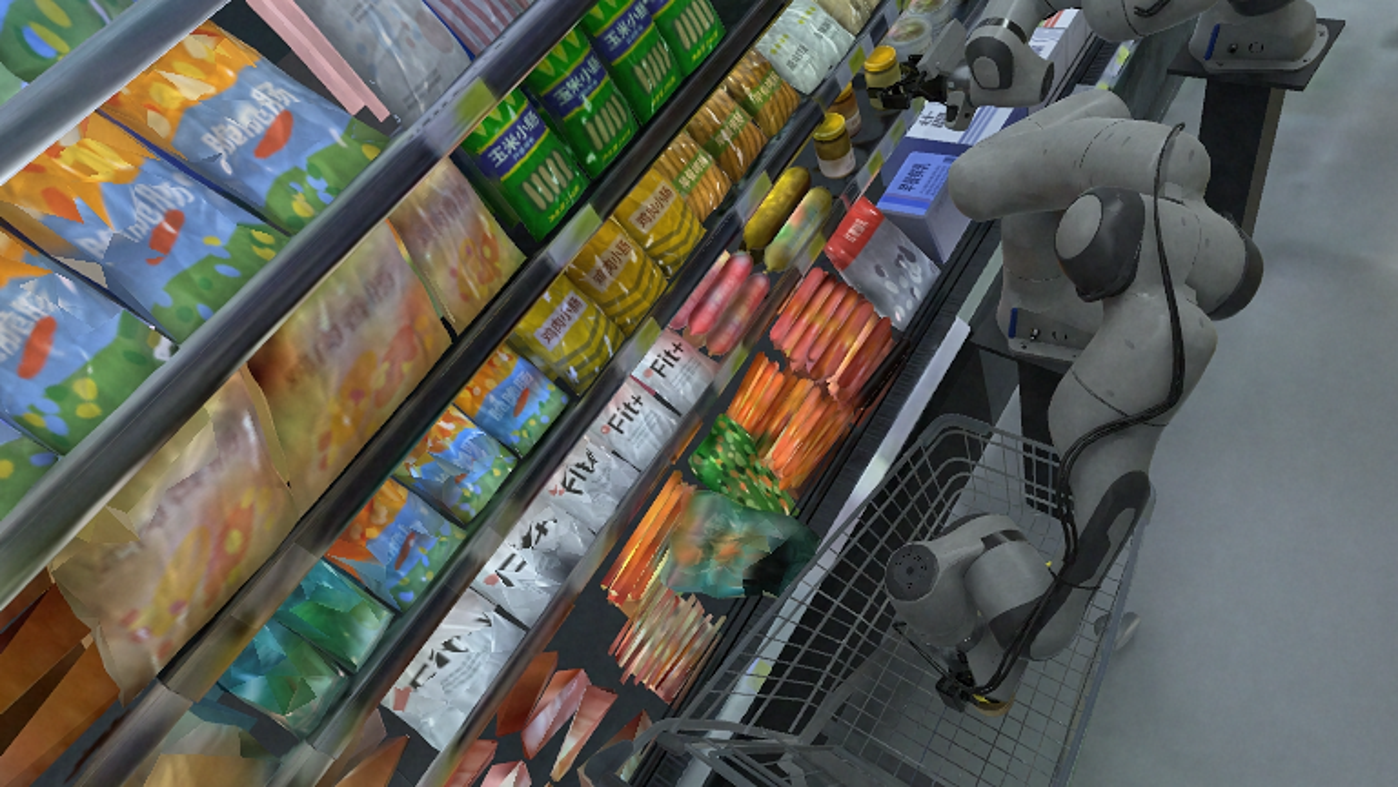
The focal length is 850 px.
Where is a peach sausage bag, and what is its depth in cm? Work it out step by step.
Location: (470, 279)
Edges: (418, 271), (491, 216)
Size in pixels = √((491 − 418)² + (271 − 216)²) = 91 px
Physical size ≈ 11.2 cm
Depth = focal length × physical size ÷ size in pixels = 850 × 11.2 ÷ 91 = 104.6 cm
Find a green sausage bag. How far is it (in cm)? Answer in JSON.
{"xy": [521, 163], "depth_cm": 103.6}
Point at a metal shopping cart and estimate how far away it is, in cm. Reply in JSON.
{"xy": [798, 758], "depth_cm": 111.5}
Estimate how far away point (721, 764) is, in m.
0.95
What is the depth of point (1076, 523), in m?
0.90
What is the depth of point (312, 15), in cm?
83.5
